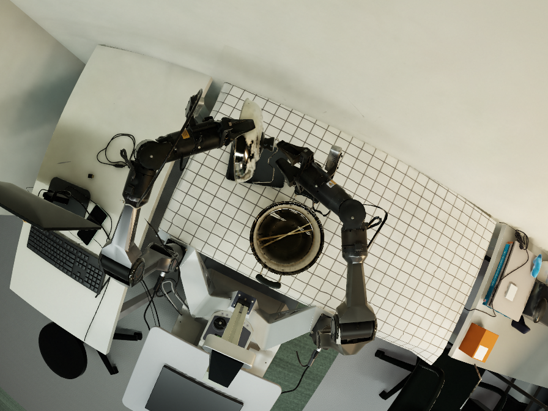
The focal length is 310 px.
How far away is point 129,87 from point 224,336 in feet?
3.292

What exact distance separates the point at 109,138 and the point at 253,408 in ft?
3.806

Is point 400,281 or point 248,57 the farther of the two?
point 400,281

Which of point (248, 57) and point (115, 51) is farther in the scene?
point (115, 51)

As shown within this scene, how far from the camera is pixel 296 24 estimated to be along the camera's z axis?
0.585 metres

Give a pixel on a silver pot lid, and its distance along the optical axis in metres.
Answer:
[252, 141], 0.666 metres

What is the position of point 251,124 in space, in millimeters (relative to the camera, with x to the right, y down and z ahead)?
(-49, -175, 649)

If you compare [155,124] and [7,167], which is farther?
[7,167]

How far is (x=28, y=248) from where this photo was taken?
3.390ft

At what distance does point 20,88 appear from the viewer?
1136mm

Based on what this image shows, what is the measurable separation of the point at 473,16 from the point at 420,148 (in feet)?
1.903

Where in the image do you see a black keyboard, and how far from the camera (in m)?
(65, 253), 1.022 m

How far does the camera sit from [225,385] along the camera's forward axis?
0.449m

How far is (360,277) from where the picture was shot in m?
0.625

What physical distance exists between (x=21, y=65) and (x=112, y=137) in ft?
2.555

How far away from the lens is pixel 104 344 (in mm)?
1022

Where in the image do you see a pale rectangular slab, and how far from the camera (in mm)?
(517, 306), 962 mm

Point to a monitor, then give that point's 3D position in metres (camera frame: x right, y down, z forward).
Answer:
(71, 210), at (-0.801, 0.015, 1.038)

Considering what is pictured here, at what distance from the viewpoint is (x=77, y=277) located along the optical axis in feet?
3.351

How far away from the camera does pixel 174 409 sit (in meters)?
0.929

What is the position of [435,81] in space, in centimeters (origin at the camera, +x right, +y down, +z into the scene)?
(33.7, -25.9, 54.7)

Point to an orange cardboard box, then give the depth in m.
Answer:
[478,337], 0.940 m
